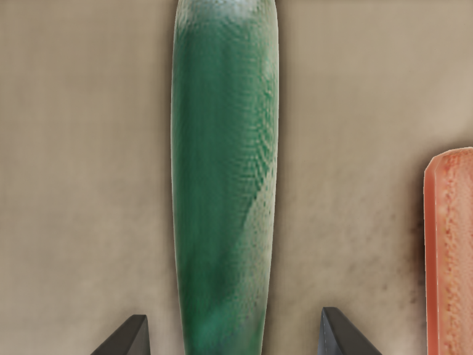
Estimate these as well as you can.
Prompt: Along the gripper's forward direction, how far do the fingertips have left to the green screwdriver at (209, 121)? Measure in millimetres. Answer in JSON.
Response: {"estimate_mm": 12}

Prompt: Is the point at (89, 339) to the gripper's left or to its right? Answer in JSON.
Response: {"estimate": "left"}

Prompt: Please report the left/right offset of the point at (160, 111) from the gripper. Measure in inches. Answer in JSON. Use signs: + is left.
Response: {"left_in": 0.7}

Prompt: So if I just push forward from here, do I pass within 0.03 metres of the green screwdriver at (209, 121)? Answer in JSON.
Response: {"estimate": false}

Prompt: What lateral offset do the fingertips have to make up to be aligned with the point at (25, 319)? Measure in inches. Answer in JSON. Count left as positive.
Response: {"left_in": 1.9}

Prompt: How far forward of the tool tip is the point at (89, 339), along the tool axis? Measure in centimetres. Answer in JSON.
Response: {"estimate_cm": 0.8}

